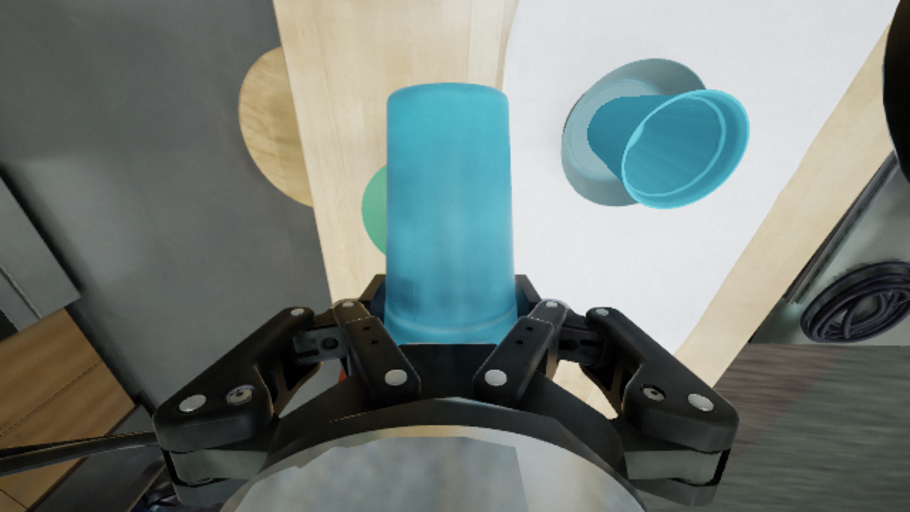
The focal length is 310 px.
The blue cup at (643, 155) closer than 110 mm to the fingertips?
=> no
